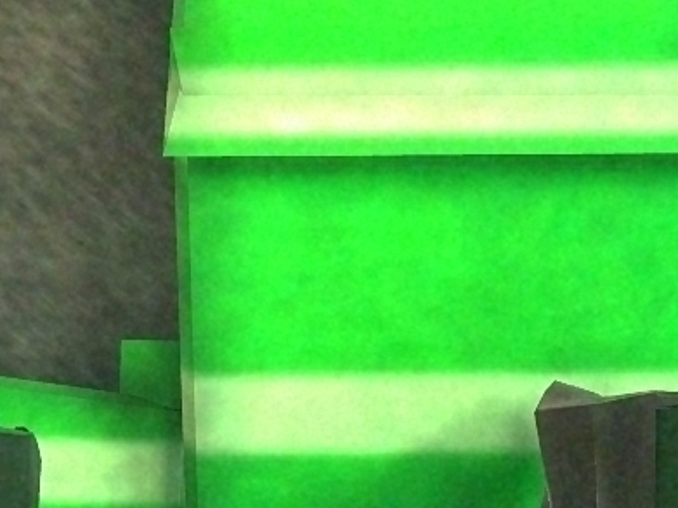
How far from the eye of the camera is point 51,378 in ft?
0.557

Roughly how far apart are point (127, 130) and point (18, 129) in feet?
0.039

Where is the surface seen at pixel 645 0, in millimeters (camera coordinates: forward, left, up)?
(134, -26, 21)

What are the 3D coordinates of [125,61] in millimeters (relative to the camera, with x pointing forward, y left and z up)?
(176, 24, 21)

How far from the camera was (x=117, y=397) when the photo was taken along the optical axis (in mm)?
161

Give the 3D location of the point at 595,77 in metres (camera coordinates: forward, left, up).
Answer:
(0.125, -0.020, 0.014)

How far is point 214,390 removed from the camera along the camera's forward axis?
13.3cm

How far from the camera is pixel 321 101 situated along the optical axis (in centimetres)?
12.5

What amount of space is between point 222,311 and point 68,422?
0.119ft

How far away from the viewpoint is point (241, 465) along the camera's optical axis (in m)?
0.135

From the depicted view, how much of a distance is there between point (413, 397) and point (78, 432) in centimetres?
4.2

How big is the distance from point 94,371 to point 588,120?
68mm

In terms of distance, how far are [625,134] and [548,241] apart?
1.1 centimetres

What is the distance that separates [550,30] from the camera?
0.411 ft

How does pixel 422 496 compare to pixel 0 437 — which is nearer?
pixel 0 437

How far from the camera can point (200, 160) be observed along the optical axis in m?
0.126

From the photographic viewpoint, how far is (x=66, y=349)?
170 mm

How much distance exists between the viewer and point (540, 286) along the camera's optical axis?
0.131 meters
